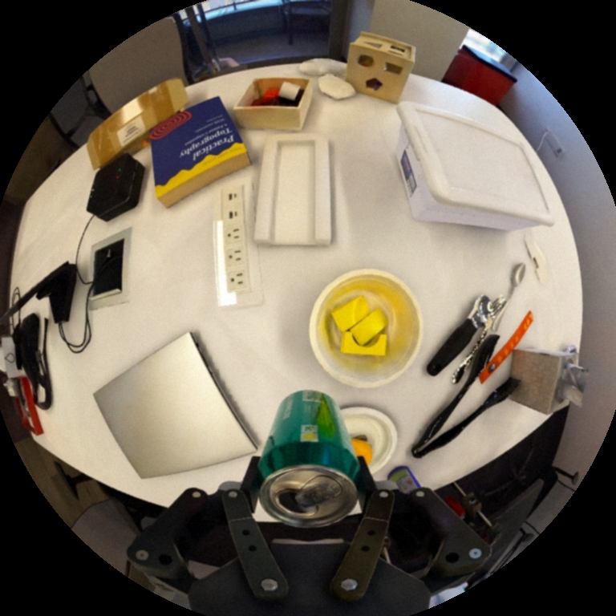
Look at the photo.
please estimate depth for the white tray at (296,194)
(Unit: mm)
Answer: 332
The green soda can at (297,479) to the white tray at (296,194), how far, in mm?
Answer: 365
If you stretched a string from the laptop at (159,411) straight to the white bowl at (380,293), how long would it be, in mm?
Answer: 427
